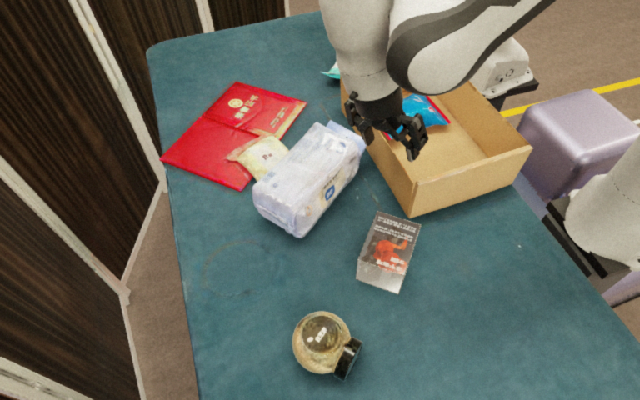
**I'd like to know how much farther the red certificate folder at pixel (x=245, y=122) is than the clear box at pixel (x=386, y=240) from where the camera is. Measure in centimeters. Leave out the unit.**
28.5

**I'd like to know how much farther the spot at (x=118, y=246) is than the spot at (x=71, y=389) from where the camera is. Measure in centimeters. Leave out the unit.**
61.6

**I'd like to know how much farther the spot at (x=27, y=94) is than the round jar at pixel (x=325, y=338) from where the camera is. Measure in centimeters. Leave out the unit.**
38.9

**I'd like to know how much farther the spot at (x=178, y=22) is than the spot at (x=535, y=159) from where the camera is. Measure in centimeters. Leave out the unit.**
62.0

